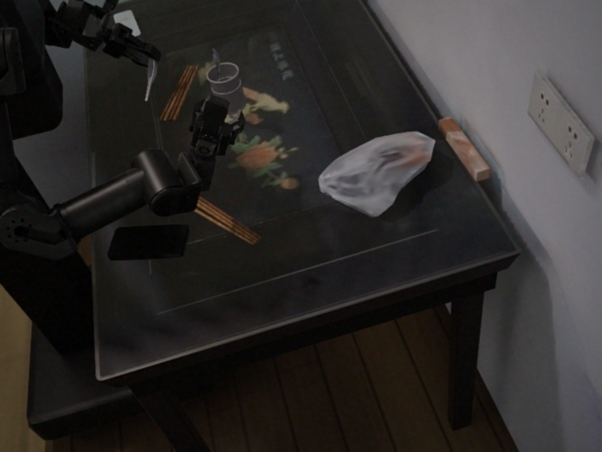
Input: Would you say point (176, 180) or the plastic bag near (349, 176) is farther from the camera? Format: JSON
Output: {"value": "plastic bag near (349, 176)"}
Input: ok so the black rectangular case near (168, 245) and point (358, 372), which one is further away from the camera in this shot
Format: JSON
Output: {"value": "point (358, 372)"}
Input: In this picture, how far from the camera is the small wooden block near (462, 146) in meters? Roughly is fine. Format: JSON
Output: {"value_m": 1.4}
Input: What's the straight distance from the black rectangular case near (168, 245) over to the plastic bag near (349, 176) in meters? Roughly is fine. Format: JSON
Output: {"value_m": 0.4}
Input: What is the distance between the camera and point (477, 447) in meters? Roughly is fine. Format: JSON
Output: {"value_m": 1.8}
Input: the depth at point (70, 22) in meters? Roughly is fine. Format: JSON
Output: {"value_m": 1.6}
